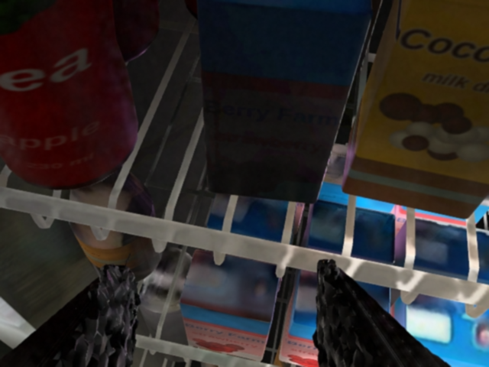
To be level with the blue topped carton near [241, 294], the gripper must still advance 9 cm.
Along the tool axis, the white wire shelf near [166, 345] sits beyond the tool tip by 11 cm.
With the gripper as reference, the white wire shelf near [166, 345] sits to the left.
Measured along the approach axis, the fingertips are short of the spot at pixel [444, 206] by 6 cm.
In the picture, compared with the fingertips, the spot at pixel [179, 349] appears lower.
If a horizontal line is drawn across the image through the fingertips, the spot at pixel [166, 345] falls below it.
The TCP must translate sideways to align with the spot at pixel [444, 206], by 7 cm to the right.
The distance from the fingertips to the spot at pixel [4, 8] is 8 cm.
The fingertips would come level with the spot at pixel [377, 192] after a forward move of 6 cm.
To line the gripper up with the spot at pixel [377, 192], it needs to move 5 cm to the right.
